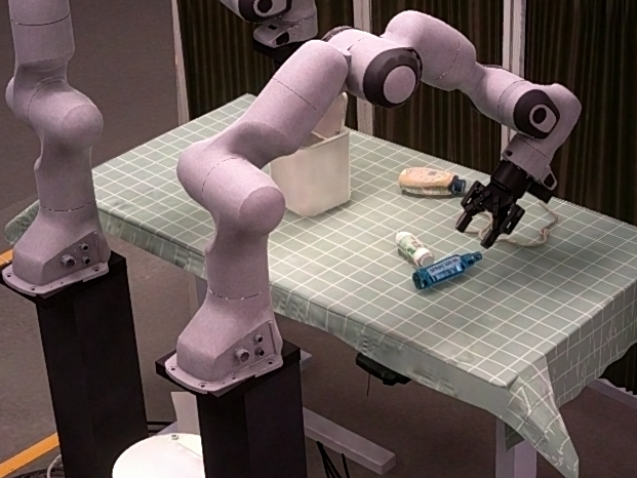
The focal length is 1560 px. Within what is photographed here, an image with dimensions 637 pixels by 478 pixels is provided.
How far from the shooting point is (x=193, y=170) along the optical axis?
268.7cm

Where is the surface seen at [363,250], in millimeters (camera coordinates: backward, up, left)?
(-3176, -24, -92)

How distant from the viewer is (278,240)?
3229mm

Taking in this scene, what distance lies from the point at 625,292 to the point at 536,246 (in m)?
0.231

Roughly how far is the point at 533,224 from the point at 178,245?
740mm

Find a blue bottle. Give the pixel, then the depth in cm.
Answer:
[441,274], 302.5 cm

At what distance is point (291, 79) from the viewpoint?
264.4 cm

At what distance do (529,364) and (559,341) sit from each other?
3.76 inches

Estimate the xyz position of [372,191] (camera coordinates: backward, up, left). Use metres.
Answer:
(-3.395, 0.104, -0.119)

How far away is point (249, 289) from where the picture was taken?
107.73 inches

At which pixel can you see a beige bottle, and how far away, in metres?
(415, 186), 3.345 metres

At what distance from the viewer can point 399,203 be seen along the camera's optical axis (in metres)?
3.341

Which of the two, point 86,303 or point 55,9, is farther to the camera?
point 86,303

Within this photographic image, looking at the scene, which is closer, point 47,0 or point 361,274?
point 47,0

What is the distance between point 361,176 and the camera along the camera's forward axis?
3.455m

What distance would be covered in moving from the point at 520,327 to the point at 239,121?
0.671m

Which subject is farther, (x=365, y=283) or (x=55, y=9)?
(x=365, y=283)

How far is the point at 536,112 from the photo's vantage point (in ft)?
9.663

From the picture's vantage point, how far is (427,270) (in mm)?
3020
